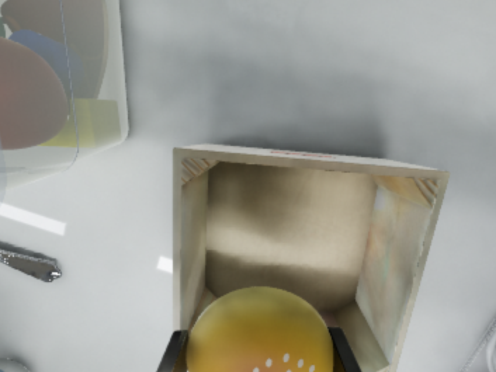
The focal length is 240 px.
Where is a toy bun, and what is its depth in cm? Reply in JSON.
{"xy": [248, 330], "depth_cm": 10.0}
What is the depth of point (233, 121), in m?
0.174
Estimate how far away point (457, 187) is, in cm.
17.7
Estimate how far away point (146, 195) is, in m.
0.190
